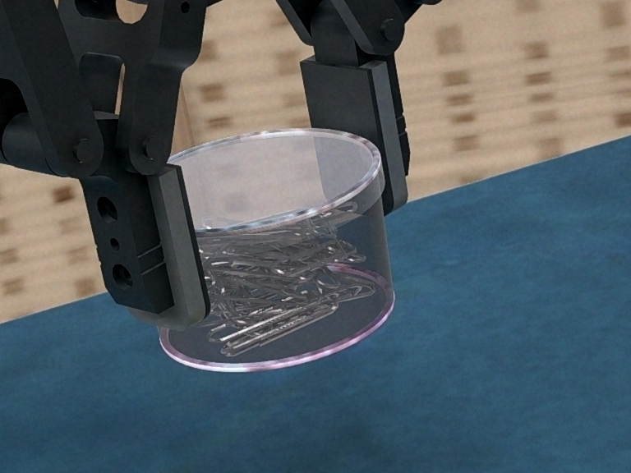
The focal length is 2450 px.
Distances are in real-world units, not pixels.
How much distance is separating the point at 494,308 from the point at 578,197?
73mm

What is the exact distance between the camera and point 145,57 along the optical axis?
1.673ft

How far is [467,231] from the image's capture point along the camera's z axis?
698 mm

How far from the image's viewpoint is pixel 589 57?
131.1cm

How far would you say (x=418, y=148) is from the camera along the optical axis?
52.65 inches

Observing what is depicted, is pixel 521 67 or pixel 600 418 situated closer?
pixel 600 418

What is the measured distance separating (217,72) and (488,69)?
5.78 inches

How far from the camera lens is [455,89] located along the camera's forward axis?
52.09 inches

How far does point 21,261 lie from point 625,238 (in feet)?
2.332

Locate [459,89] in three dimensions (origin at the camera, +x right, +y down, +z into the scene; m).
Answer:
(0.078, -0.080, 1.323)

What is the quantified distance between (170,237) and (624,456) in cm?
11.8

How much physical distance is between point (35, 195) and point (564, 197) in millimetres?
660

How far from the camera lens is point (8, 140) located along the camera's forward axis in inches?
20.11

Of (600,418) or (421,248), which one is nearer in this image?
(600,418)

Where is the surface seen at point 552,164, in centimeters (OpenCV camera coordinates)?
(7.1, -2.2, 73.3)

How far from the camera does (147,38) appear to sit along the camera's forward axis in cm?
51.0

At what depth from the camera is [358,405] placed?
0.607 m

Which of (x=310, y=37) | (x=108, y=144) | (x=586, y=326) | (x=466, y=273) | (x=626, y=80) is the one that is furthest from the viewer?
(x=626, y=80)

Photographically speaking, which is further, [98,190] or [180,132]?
[180,132]

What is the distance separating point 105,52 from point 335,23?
69 millimetres

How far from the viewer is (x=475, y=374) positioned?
0.612 metres

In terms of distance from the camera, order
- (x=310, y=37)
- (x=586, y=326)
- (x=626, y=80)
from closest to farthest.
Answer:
1. (x=310, y=37)
2. (x=586, y=326)
3. (x=626, y=80)

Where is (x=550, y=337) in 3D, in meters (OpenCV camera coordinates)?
(0.060, 0.026, 0.623)
